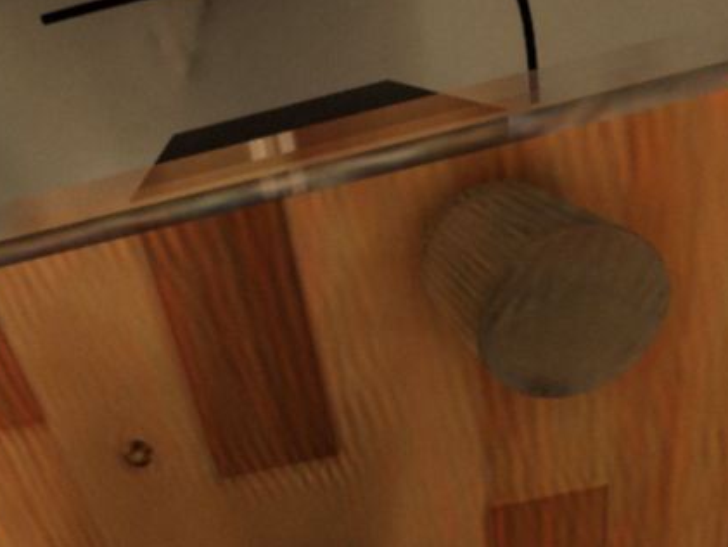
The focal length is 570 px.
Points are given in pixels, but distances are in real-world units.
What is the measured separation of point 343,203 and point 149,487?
3.03 inches

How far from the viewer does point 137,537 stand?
0.13m

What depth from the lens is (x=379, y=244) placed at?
11.2cm

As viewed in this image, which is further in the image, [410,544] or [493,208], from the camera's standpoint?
[410,544]

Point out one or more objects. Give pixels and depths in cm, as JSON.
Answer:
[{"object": "cylinder", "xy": [510, 286], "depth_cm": 8.6}]

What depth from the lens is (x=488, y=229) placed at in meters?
0.10

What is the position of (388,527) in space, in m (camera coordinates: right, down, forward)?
(0.005, 0.062, 0.138)

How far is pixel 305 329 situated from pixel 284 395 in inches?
0.63

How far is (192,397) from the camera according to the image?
11.5 cm

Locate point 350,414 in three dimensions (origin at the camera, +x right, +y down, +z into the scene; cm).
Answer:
(-0.4, 3.1, 12.4)

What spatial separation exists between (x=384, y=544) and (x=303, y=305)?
0.07 m

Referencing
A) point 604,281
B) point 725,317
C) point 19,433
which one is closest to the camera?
point 604,281

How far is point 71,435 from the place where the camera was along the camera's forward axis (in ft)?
0.37

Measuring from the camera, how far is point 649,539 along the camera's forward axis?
0.508ft

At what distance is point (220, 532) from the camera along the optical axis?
13.0cm

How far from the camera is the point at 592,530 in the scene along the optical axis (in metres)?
0.15

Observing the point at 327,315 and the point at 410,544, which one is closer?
the point at 327,315

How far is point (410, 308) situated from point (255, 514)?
0.202ft
